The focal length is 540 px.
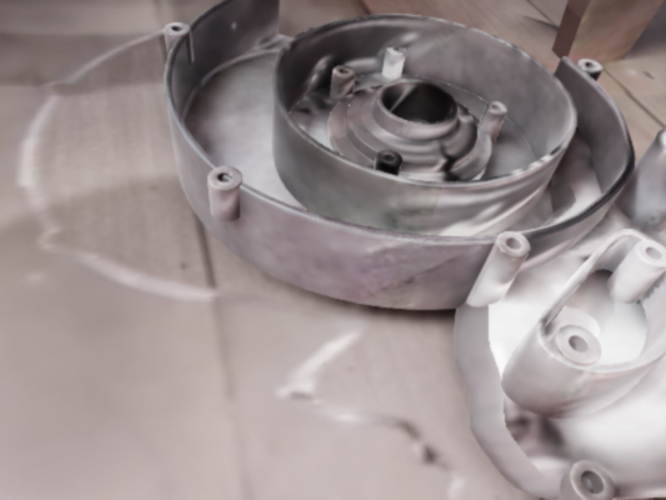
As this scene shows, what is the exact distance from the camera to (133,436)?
0.221 m

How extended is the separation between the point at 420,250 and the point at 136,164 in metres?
0.194

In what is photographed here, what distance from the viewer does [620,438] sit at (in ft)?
0.703

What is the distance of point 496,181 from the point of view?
0.253 metres

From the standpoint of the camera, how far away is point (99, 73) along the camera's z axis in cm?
38.6

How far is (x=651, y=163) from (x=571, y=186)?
47mm

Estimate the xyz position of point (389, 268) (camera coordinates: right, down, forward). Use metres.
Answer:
(0.024, 0.008, 0.235)

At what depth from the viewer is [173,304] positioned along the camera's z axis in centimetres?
26.5

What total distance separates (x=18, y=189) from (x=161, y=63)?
0.152m

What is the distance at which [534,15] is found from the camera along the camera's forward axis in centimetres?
51.0

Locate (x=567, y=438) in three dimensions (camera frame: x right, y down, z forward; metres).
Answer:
(0.091, 0.073, 0.212)

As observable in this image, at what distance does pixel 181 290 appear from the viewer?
10.66 inches

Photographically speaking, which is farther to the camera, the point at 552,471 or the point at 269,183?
the point at 269,183

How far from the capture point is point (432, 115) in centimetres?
33.6

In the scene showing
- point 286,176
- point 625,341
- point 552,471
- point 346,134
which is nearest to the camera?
point 552,471

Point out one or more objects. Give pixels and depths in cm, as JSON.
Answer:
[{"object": "grey engine case", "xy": [489, 134], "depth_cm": 33.3}]

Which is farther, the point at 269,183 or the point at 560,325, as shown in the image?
the point at 269,183

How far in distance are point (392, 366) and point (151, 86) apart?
264mm
